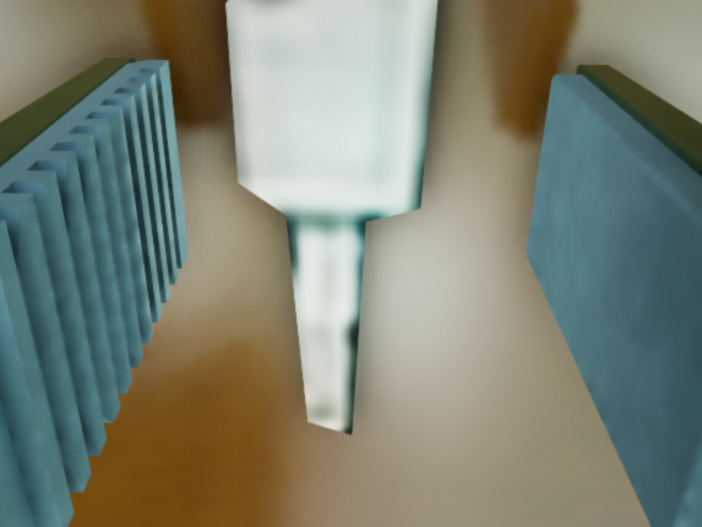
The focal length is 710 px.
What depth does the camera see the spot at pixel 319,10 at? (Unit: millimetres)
80 millimetres
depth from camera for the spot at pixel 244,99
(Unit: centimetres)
8.7 centimetres
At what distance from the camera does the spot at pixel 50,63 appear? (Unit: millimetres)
89 millimetres
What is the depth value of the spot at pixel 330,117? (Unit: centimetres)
8.9 centimetres
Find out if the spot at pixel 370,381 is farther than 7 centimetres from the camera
yes
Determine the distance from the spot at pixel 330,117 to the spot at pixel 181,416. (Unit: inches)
3.0 inches
